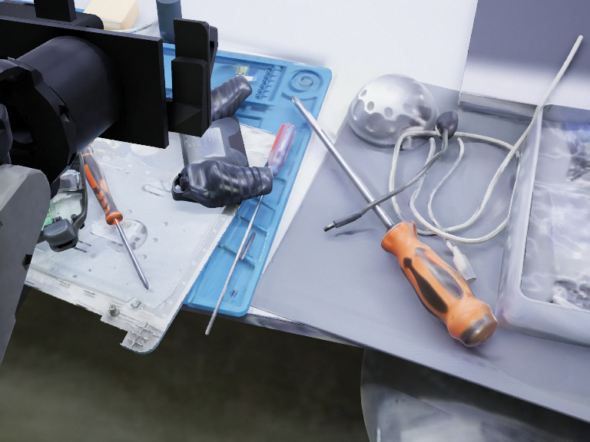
**Question:** Between the orange large screwdriver at (399, 239) and pixel (156, 315), what's the distance? Use a full sentence.
**Answer:** Going straight from the orange large screwdriver at (399, 239) to pixel (156, 315) covers 20.1 centimetres.

**Question:** Can you tell how far the black ribbed grip at (220, 159) is from the camera? Use a full sentence.
**Answer:** Seen from the camera, the black ribbed grip at (220, 159) lies at a depth of 61.4 centimetres.

**Question:** What distance separates the red handled screwdriver at (279, 159) from the orange black screwdriver at (110, 212)? Use a full sentence.
**Answer:** The orange black screwdriver at (110, 212) lies at a distance from the red handled screwdriver at (279, 159) of about 15.5 centimetres.

**Question:** please estimate depth for the dark grey cable at (449, 126)
Use a full sentence.
**Answer:** The camera's distance to the dark grey cable at (449, 126) comes out to 63.0 centimetres.

**Question:** From the camera, how far is the white cord at (462, 240)? Use a full sentence.
**Answer:** The distance between the lens and the white cord at (462, 240) is 56.0 centimetres.

